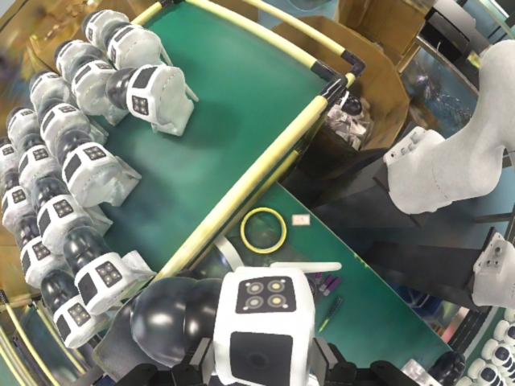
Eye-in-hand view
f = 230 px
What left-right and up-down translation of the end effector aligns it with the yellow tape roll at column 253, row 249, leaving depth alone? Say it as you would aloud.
left: ten millimetres, then up: forty-three millimetres
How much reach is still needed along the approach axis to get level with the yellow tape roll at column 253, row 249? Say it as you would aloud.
three hundred millimetres
